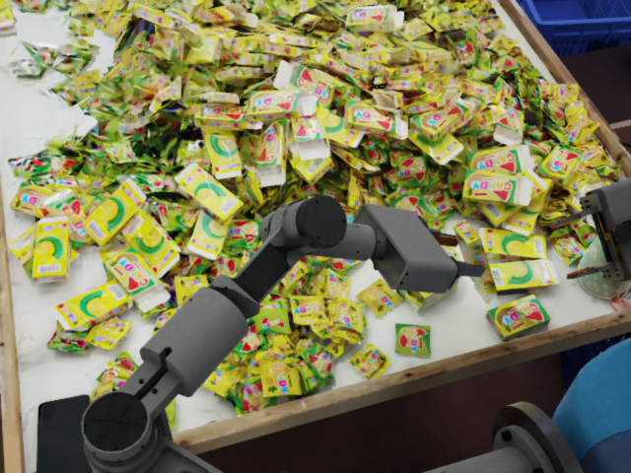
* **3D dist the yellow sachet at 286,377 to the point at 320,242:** 1.4 feet
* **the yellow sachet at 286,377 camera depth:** 4.1 feet
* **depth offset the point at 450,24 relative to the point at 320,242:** 2.9 feet
